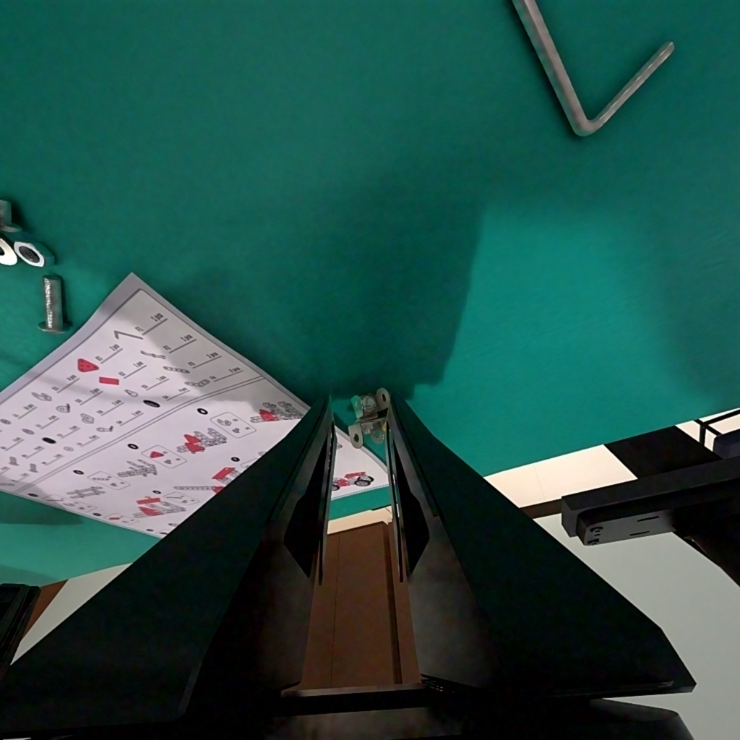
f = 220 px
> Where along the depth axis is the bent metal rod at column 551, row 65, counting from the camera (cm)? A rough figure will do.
5 cm
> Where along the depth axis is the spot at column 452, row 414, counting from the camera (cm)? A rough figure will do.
12 cm
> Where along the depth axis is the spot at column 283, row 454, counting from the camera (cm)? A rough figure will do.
6 cm
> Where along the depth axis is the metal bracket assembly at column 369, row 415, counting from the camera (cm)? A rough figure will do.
10 cm
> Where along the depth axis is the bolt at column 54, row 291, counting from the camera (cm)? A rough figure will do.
7 cm
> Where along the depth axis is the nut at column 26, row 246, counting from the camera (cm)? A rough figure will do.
6 cm
